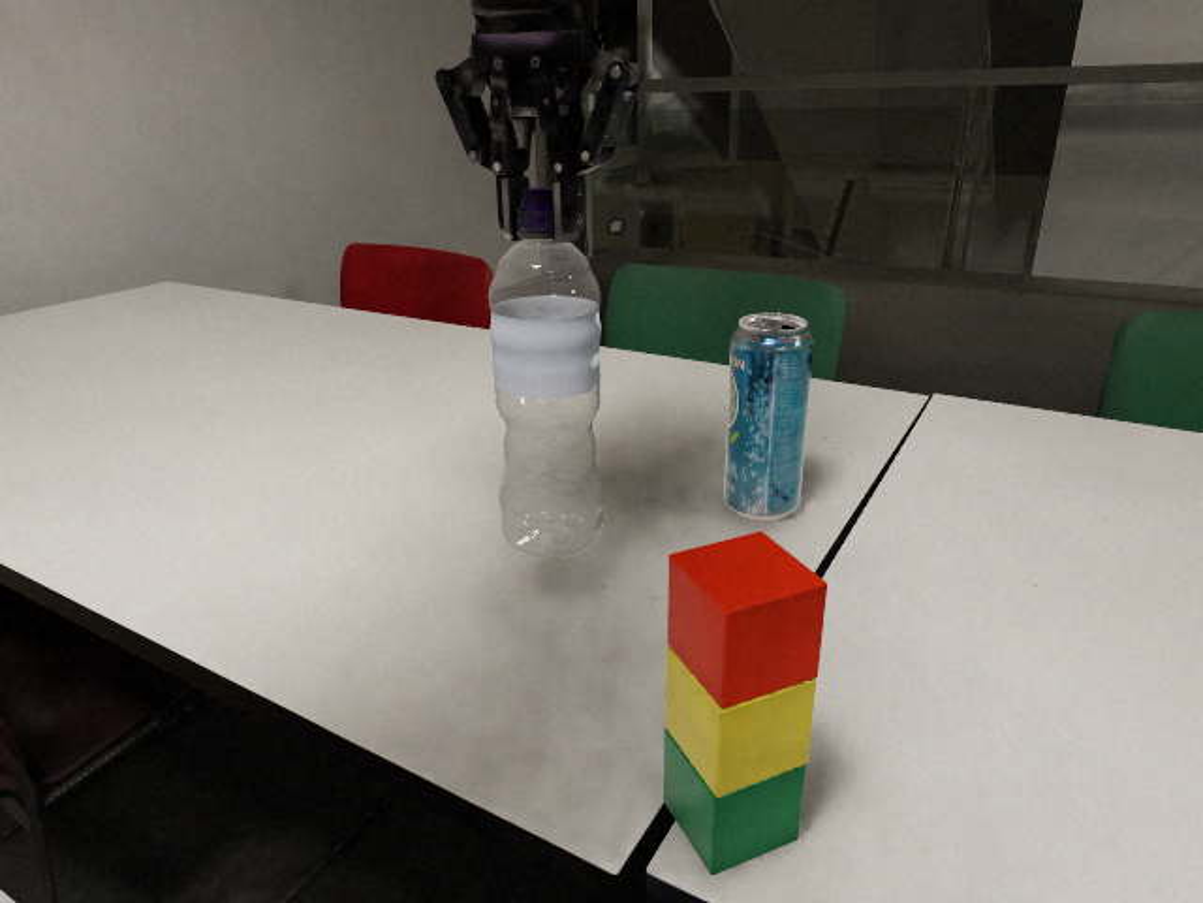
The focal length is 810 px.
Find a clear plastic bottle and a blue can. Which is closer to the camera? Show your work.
Clear plastic bottle: at (562, 316), depth ≈ 50.2 cm
Blue can: at (773, 341), depth ≈ 62.7 cm
Comparison: 50.2 < 62.7
Closer to the camera: clear plastic bottle
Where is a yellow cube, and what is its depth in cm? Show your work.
Pixel: (750, 736)
Opposite edges: (665, 718), (809, 734)
Size in the image = √((809 - 665)² + (734 - 718)²) = 145 px
Actual size ≈ 6.8 cm
Distance from the camera = focal length × actual size / size in the image = 810 × 6.8 / 145 = 38.0 cm
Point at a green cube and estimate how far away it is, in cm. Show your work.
Pixel: (702, 813)
Opposite edges: (663, 798), (800, 813)
Size in the image = √((800 - 663)² + (813 - 798)²) = 138 px
Actual size ≈ 6.9 cm
Distance from the camera = focal length × actual size / size in the image = 810 × 6.9 / 138 = 40.5 cm
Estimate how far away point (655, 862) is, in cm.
38.9
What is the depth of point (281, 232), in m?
1.996
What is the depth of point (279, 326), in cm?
132.6
